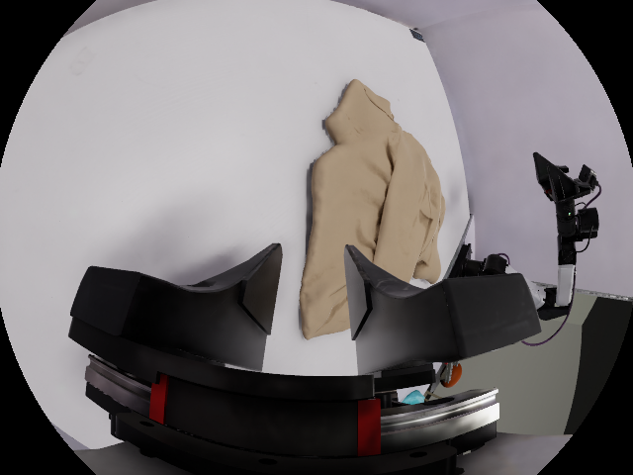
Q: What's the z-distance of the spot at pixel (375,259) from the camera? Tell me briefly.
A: Looks like 10.9 inches.
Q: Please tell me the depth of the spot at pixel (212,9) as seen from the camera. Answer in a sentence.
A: That's 5.2 inches.
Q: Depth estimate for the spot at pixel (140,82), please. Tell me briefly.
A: 4.6 inches from the camera.
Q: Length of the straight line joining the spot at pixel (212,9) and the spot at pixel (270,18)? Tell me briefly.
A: Around 3.0 inches, point to point.
